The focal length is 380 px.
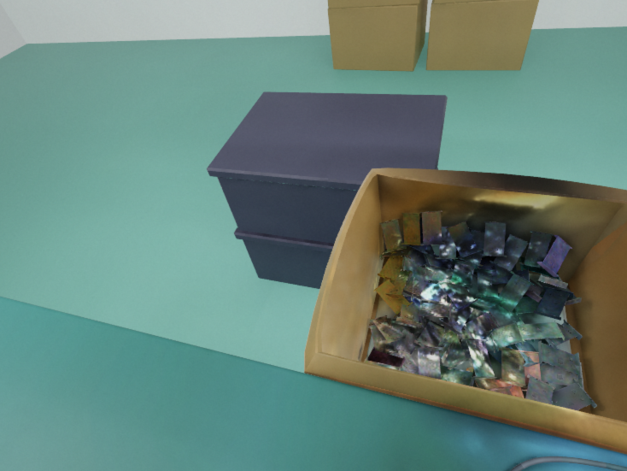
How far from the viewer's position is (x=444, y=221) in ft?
2.464

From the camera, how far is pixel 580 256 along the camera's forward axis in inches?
28.14

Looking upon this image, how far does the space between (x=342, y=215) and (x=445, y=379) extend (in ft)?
1.734

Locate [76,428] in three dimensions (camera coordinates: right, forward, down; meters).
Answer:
(-0.263, 0.421, 0.214)

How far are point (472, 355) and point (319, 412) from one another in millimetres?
354

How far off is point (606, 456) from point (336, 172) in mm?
758

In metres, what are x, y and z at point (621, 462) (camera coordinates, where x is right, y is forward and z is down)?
(0.270, 0.337, 0.199)

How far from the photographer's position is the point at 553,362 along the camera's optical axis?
624 millimetres

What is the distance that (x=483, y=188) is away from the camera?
2.183 feet

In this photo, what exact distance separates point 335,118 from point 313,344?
33.76 inches

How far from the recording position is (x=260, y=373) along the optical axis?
435mm

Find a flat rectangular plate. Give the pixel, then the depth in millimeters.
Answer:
[448,252], 745 millimeters

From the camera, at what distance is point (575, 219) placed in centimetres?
65.6

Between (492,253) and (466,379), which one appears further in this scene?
(492,253)

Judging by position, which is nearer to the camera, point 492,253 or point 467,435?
point 467,435

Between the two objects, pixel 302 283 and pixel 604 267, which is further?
pixel 302 283

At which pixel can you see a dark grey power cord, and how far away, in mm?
(543, 459), 342 mm

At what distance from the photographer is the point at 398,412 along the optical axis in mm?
389

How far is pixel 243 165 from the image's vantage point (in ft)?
3.454
